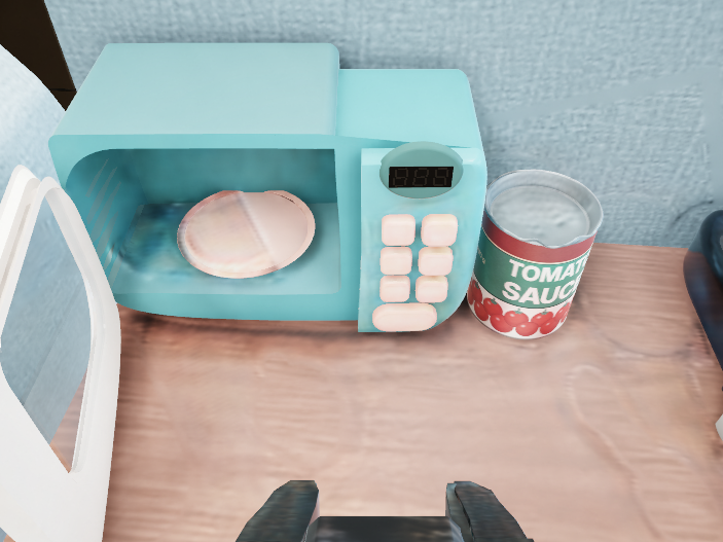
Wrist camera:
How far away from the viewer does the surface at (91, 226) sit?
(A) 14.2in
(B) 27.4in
A
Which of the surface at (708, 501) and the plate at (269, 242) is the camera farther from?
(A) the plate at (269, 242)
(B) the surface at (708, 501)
A
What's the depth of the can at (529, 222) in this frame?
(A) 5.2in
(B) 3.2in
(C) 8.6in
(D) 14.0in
D
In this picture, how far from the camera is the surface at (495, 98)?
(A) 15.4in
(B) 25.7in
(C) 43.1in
A
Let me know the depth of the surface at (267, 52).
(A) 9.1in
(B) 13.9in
B
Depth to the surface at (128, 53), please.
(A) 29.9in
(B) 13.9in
B
